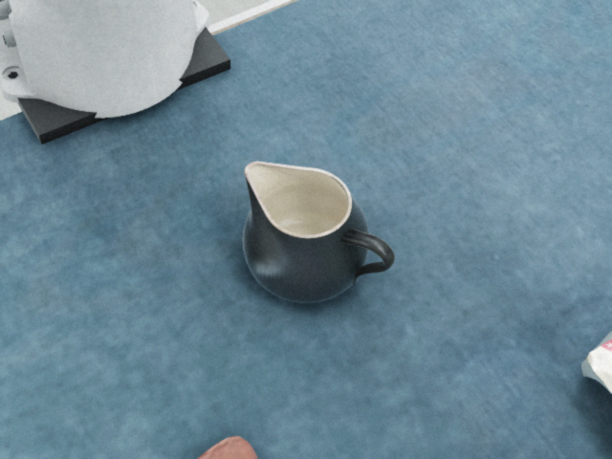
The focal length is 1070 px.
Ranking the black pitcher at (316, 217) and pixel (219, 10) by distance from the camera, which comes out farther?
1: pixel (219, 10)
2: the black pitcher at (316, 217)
1: pixel (219, 10)
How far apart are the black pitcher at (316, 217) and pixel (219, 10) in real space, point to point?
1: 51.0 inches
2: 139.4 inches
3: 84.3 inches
1: 51.0 inches
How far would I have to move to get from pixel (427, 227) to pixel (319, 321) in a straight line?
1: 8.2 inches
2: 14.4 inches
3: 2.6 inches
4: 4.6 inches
4: 4.6 inches
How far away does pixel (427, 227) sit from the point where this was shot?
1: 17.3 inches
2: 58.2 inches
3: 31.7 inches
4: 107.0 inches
3: 31.7 inches
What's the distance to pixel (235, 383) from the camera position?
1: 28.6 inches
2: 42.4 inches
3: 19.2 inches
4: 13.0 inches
1: 28.6 inches
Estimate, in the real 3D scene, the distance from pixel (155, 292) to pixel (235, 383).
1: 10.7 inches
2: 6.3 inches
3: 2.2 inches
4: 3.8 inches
4: 3.8 inches
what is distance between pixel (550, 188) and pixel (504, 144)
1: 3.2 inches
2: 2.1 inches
2: 2.1 inches
